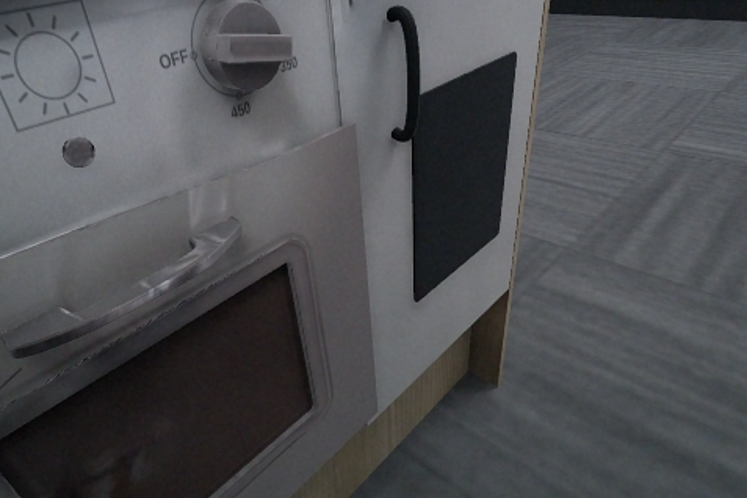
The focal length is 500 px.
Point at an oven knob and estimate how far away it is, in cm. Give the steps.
Pixel: (249, 50)
Opposite edges: (210, 75), (271, 14)
Size in pixels = √((271 - 210)² + (75 - 14)²) = 86 px
Real size ≈ 4.4 cm
Distance from the camera = focal length · real size / size in pixels = 500 · 4.4 / 86 = 25.6 cm
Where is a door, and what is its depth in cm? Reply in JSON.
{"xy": [458, 176], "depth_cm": 47.0}
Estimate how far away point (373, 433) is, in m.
0.651
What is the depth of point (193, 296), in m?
0.291
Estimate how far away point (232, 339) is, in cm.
33.2
